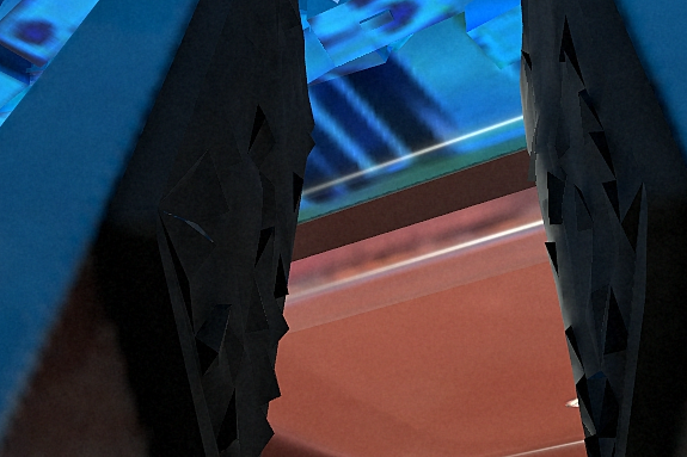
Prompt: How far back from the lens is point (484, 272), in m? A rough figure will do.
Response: Estimated at 0.15 m.

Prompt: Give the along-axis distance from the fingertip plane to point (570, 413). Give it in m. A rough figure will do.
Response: 0.16 m forward.

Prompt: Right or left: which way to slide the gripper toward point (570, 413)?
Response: Right, no doubt.

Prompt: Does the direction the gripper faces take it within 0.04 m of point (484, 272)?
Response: No.

